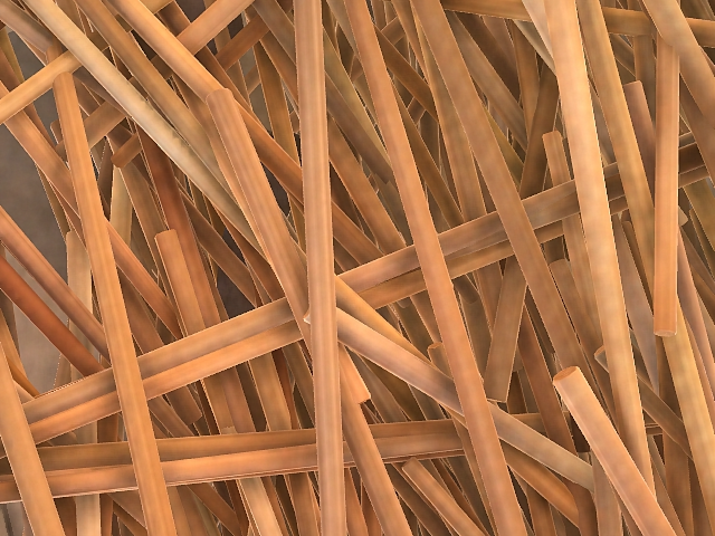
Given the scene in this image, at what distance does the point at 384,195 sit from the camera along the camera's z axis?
22.9 cm

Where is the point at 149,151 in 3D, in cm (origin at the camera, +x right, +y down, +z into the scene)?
(-6.1, -3.4, 23.0)

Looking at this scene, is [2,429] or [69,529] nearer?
[2,429]

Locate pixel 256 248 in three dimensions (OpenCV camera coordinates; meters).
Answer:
(-0.029, -0.006, 0.223)

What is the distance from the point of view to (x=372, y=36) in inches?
8.12

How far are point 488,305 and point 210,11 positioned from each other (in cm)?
11.1

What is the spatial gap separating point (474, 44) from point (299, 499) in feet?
0.461

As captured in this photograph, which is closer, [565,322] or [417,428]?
[565,322]

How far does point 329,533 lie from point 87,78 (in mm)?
134

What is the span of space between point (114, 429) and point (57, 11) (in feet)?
0.389

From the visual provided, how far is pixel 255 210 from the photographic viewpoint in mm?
200

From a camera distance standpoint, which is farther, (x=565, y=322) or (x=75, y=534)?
(x=75, y=534)

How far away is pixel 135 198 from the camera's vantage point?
24.4 cm

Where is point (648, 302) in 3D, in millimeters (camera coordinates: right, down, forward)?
(84, 10, 226)

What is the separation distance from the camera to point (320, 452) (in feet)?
0.613

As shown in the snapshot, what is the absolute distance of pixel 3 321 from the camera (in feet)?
0.725

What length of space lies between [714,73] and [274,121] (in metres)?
0.124

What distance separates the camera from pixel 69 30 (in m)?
0.202

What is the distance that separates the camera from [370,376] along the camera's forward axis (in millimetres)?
233

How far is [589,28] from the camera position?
0.187m

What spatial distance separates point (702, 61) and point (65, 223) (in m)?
0.197
